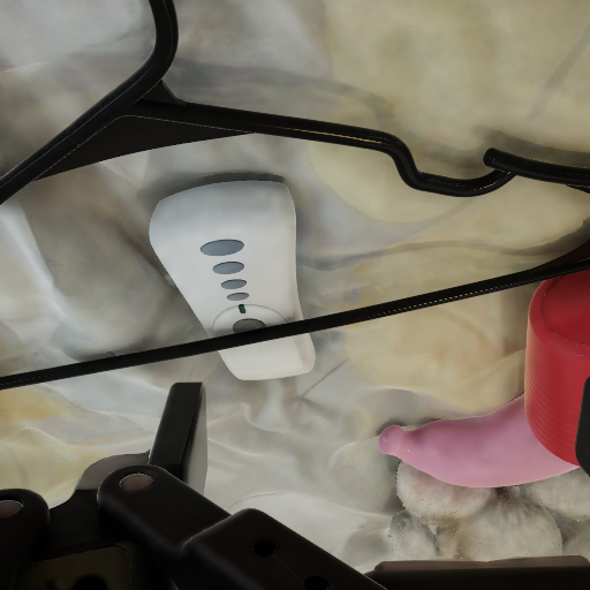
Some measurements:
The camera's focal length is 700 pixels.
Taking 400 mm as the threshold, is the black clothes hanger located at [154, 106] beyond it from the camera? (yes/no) No.
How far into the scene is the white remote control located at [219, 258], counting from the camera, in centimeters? Around 29.0 cm.
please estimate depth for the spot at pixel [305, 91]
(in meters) Depth: 0.252 m.
